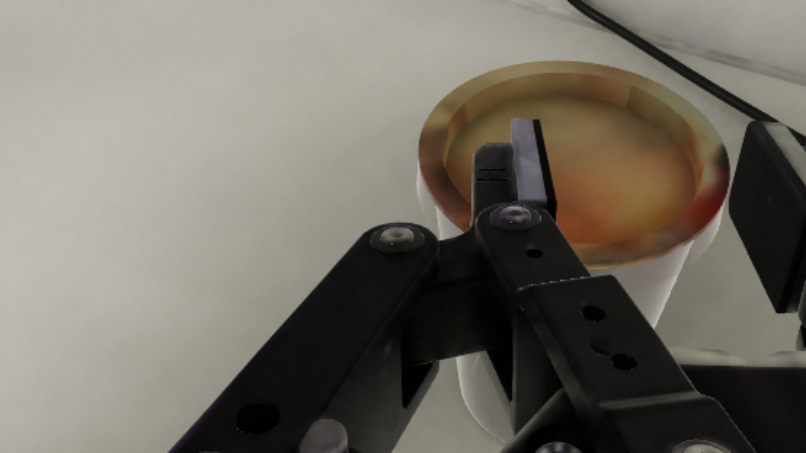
gripper line-up move for the spot at pixel 19,271	left by 26.0 cm and down by 15.1 cm
three-part gripper move to the spot at pixel 470,433	left by 3.4 cm, down by 17.5 cm and forward by 9.2 cm
the spot at pixel 544,117 fingertip range	12.0 cm
viewer distance to the spot at pixel 19,271	39.7 cm
